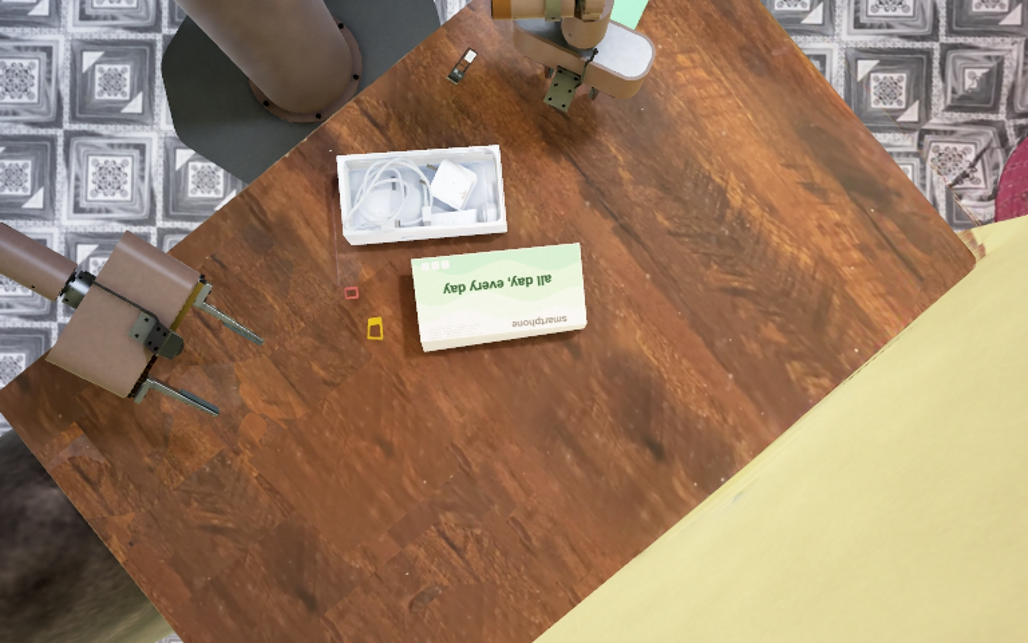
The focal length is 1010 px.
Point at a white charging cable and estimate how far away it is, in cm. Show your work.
Position in the image: (427, 208)
Opposite edges: (387, 159), (387, 229)
Span in pixels = 229 - 159 = 70 px
Actual span ≈ 7.6 cm
Distance = focal length · actual span / span in pixels = 1010 · 7.6 / 70 = 109.7 cm
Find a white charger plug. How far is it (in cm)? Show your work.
Position in the image: (463, 181)
Opposite edges: (439, 198), (458, 163)
Span in pixels = √((458 - 439)² + (198 - 163)²) = 40 px
Actual span ≈ 4.5 cm
Distance = focal length · actual span / span in pixels = 1010 · 4.5 / 40 = 113.6 cm
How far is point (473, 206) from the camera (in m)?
1.171
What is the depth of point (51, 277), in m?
0.964
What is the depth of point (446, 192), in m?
1.148
